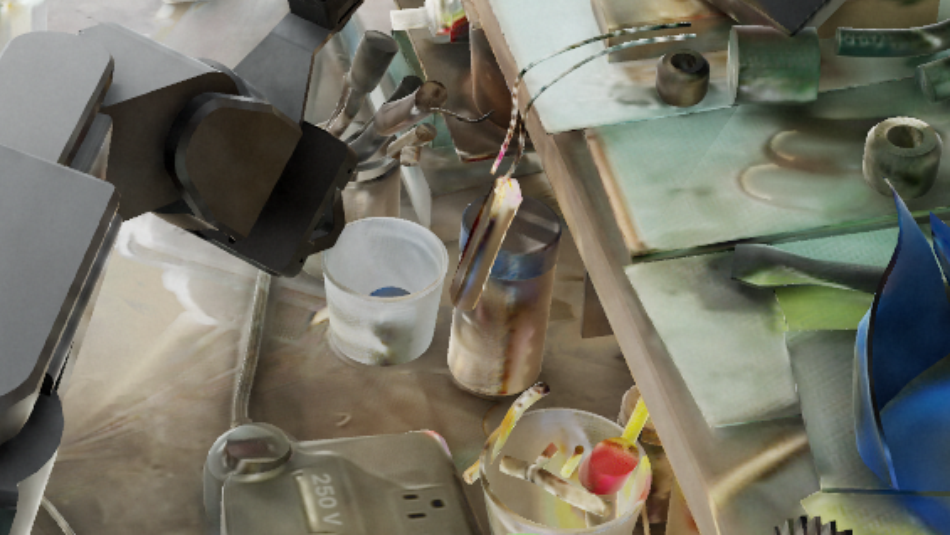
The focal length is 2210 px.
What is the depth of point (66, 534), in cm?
105.9
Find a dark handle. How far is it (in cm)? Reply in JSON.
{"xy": [767, 263], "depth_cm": 67.7}
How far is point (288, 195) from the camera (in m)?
0.980
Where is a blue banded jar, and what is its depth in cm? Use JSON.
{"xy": [496, 349], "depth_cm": 113.1}
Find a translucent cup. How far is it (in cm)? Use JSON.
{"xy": [345, 271], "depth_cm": 118.9}
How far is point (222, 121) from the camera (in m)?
0.907
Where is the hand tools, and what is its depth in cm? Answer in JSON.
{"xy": [404, 110], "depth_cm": 112.5}
